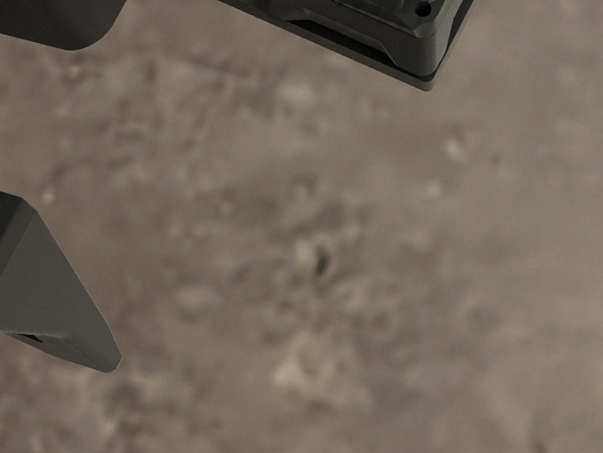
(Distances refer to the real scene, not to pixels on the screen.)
Calculate the distance from the spot at <302, 31> to the spot at <111, 21>. Roughly is fine. Spell it out.
Answer: Five centimetres.
whether the spot at <90, 333> is farther from the viewer than the spot at <352, 25>
(Y/N)
Answer: Y.
Tell me how far it is between the spot at <90, 333> and the spot at <70, 31>. Roughly is fine. Spell it out.
Answer: Six centimetres.
Camera-to-spot at <70, 31> range? Roughly is fine. Spell it out.
Answer: Forty-four centimetres.
What's the camera's distance to the spot at <302, 31>? Roughly is fine. Spell it out.
Answer: Forty centimetres.
Work out how far the spot at <452, 40> is from the camera's viewpoint. Roughly is fine. Spell it out.
Answer: Forty centimetres.
